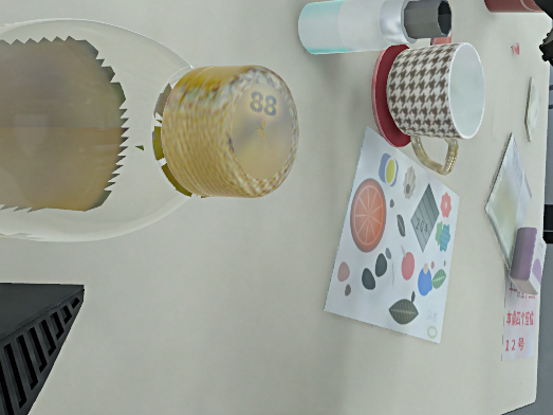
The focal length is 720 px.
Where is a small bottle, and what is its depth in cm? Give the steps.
Location: (413, 16)
Opposite edges: (298, 28), (451, 18)
Apparent size = sqrt((451 - 298)^2 + (28 - 18)^2) = 153 px
Real size ≈ 10.4 cm
Depth = focal length * real size / apparent size = 720 * 10.4 / 153 = 48.9 cm
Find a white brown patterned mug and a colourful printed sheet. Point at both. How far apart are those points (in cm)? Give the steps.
White brown patterned mug: pixel (426, 97), depth ≈ 56.5 cm
Colourful printed sheet: pixel (400, 273), depth ≈ 61.8 cm
Offset in the image plane ≈ 15.1 cm
Depth offset = 61.8 - 56.5 = 5.3 cm
Total distance = sqrt(offset in the image plane^2 + depth offset^2) = sqrt(15.1^2 + 5.3^2) = 16.0 cm
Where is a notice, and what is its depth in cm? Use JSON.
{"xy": [522, 336], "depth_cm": 90.5}
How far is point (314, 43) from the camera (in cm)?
49.2
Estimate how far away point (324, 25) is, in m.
0.482
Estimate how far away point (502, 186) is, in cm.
82.7
